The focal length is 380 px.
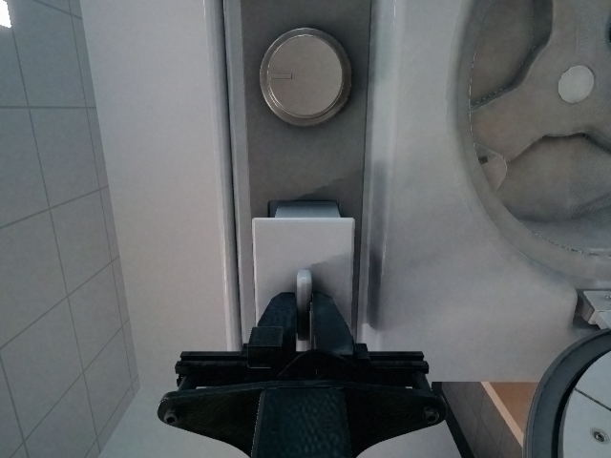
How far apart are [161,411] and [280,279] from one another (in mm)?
78

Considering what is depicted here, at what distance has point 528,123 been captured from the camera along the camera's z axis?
310 mm

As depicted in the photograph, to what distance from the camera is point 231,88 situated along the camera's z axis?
0.704 ft

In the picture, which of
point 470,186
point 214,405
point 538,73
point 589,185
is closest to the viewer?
point 214,405

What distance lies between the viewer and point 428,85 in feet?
0.646

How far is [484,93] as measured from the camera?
31.5 cm

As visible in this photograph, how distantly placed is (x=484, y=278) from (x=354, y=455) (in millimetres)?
136

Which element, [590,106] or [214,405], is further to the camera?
[590,106]

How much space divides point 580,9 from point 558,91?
0.190ft

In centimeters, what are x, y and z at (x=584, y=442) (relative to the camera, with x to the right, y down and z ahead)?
(12.2, 9.3, 16.8)

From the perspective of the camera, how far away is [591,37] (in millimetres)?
291

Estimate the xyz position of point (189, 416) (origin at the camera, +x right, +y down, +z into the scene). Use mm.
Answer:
(-41, 66, 134)

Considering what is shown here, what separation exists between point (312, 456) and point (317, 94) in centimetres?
15.9

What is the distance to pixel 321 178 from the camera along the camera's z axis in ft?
0.742

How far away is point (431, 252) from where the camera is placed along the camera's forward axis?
22.4 centimetres

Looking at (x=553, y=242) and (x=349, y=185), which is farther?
(x=553, y=242)

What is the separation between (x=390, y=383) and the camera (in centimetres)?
15.0
